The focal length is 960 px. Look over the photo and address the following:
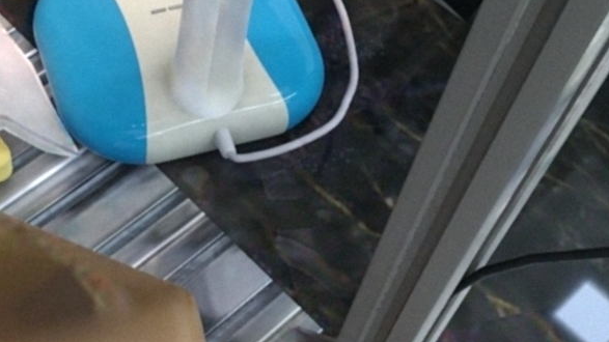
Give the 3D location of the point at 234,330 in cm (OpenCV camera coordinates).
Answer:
(-4.0, 9.1, 54.5)

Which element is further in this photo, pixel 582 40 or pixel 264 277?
pixel 264 277

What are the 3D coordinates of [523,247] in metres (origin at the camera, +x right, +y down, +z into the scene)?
(0.128, 0.046, 0.595)

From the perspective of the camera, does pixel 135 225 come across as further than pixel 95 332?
Yes

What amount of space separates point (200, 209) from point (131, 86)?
0.085 metres

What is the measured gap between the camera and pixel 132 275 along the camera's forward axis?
0.345 meters

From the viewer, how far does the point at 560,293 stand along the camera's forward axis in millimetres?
583

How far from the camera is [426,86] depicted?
2.128ft

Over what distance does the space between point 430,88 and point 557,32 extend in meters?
0.395

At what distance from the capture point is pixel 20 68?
58.5 centimetres

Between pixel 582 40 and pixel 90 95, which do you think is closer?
pixel 582 40

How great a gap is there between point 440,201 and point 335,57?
31.7cm

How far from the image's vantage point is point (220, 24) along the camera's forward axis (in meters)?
0.507

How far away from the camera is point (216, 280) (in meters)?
0.546

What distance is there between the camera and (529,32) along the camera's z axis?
0.898ft

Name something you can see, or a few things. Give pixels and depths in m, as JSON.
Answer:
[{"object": "white lamp power cord", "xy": [275, 152], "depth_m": 0.561}]

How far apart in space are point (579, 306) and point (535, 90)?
0.340 metres

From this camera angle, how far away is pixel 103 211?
555mm
